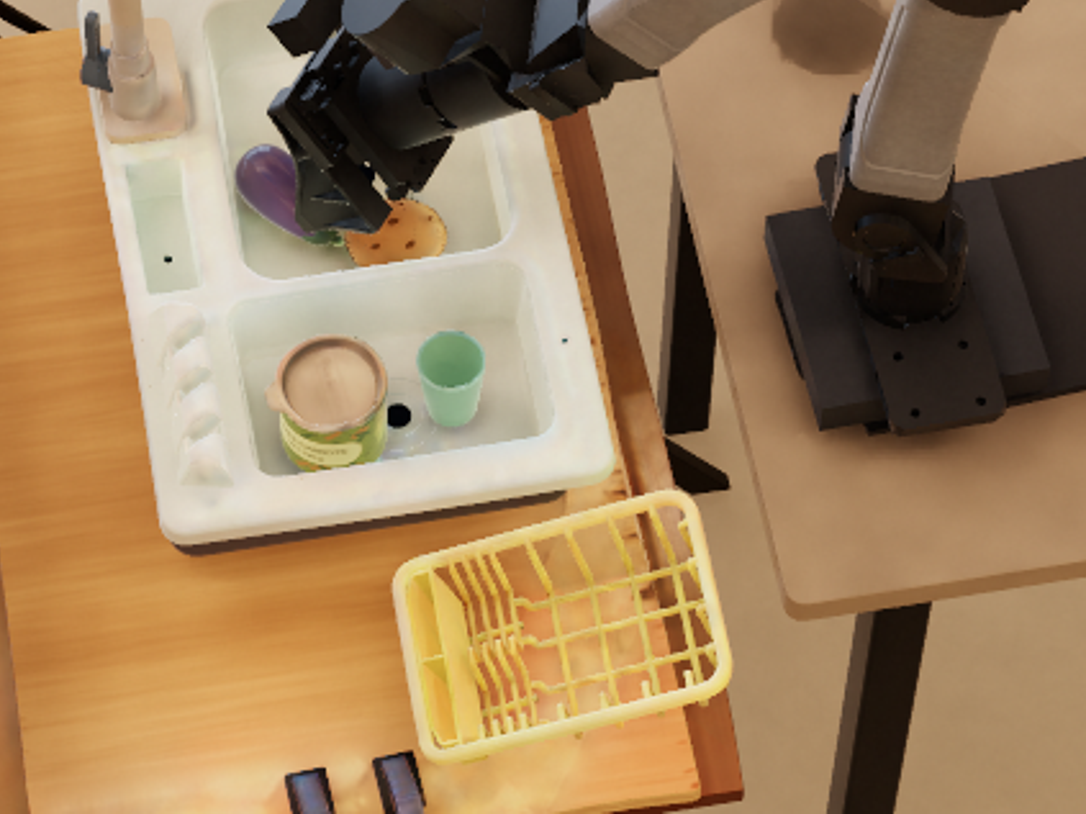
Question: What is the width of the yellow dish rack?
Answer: Approx. 0.6 feet.

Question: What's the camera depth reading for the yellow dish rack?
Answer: Approx. 8.7 feet.

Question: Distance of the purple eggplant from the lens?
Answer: Approx. 9.1 feet.

